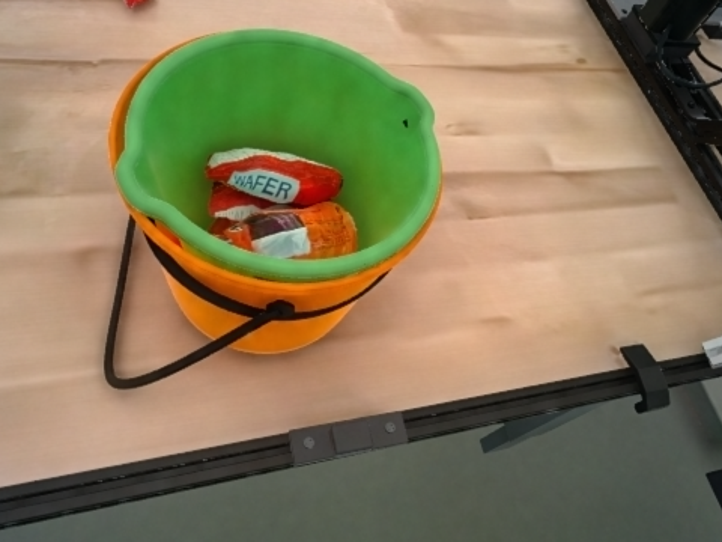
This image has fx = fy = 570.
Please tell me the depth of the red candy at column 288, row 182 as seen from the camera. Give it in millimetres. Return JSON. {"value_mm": 366}
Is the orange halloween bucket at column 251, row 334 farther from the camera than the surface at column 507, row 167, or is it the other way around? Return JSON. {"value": "surface at column 507, row 167"}
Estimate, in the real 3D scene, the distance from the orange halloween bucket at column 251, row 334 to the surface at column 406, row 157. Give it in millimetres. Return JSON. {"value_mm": 141}
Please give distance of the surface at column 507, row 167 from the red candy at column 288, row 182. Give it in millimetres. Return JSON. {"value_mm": 253}
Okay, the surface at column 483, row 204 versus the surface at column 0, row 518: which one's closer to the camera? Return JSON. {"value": "surface at column 0, row 518"}
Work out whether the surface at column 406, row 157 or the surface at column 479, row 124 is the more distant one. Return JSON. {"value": "surface at column 479, row 124"}
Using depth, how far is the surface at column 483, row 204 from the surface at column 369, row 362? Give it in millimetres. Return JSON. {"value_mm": 188}
